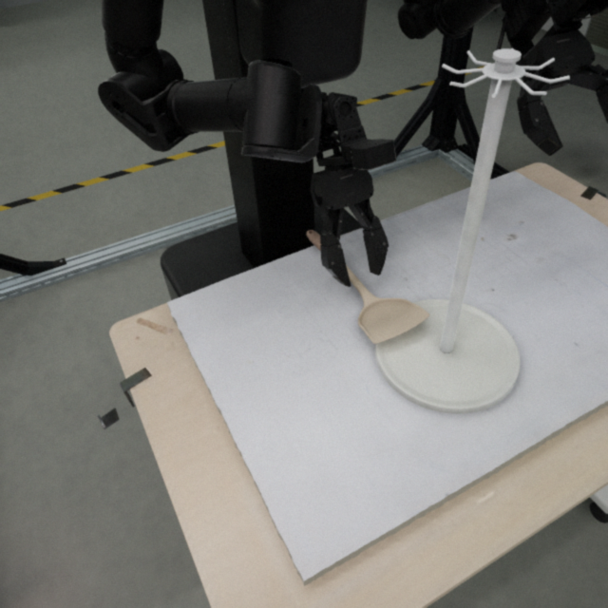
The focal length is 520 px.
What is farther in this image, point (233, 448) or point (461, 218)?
point (461, 218)

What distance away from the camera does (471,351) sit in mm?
772

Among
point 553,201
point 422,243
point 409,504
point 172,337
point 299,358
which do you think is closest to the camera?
point 409,504

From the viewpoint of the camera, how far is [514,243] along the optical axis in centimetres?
96.1

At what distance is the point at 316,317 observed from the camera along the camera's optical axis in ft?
2.79

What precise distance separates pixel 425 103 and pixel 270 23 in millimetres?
1640

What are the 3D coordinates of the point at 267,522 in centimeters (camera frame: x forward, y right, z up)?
(64.2, -4.5, -26.7)

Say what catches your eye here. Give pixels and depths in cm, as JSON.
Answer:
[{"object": "white utensil stand", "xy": [461, 352], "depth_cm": 77.2}, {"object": "beige spatula", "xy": [392, 313], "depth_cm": 82.4}]

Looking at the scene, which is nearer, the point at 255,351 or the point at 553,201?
the point at 255,351

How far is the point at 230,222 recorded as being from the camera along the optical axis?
6.871 feet

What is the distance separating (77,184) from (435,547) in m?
2.27

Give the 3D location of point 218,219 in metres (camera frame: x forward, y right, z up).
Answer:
(2.072, -0.336, 0.333)

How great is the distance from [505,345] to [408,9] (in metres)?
0.68

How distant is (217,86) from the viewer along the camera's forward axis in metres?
0.76

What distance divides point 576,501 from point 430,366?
24.3 centimetres

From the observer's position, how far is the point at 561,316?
2.725 ft

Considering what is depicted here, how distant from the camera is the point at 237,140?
115.2cm

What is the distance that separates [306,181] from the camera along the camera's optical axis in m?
1.21
